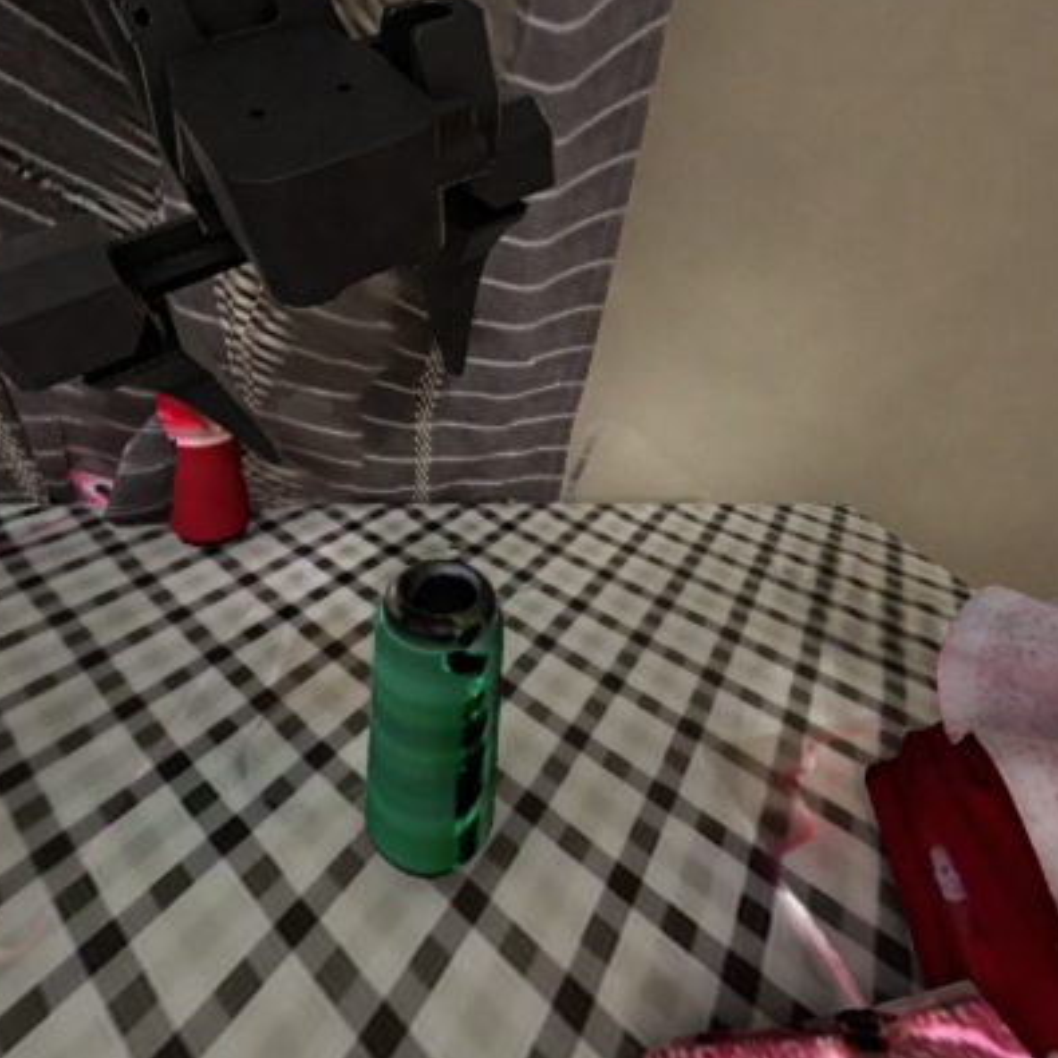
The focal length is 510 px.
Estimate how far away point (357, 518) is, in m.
0.389
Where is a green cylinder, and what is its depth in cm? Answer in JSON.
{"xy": [432, 617], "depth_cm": 14.1}
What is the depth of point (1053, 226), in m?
0.401
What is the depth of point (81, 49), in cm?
24.5
